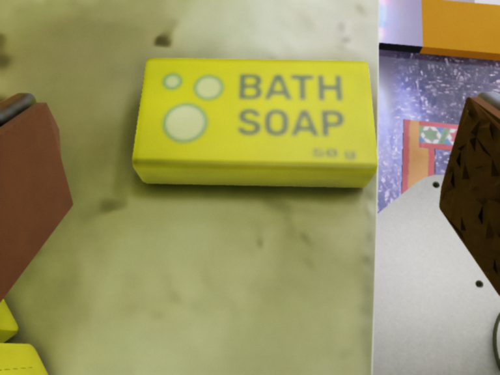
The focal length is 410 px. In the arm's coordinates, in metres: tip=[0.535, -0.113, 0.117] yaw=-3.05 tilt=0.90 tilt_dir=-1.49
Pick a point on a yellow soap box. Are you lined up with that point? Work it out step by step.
Yellow soap box: pixel (327, 105)
Where the gripper would land, going straight down: (253, 210)
Error right in the image ~ 0.022 m
Error up in the image ~ 0.027 m
Image right, in the arm's axes = (cos(yaw), sin(yaw)) = (cos(-3.05), sin(-3.05)) = (-0.996, -0.091)
Image up, in the arm's axes = (-sin(yaw), cos(yaw)) = (0.091, -0.996)
Move = error right * image right + error up * image up = 0.022 * (-0.996, -0.091) + 0.027 * (0.091, -0.996) = (-0.019, -0.029) m
Target = tip + move = (0.535, -0.113) + (-0.019, -0.029) = (0.516, -0.142) m
Length of the move = sqrt((-0.019)**2 + (-0.029)**2) = 0.035 m
Lined up (within 0.02 m)? 0.035 >= 0.02, so no
